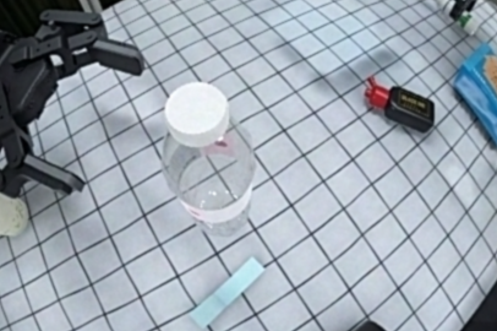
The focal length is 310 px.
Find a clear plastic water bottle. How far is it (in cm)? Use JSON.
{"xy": [202, 189], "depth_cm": 16.8}
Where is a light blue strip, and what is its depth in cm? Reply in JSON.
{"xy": [238, 287], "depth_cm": 28.8}
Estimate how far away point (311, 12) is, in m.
0.46
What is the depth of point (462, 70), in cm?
35.2
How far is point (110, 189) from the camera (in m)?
0.34
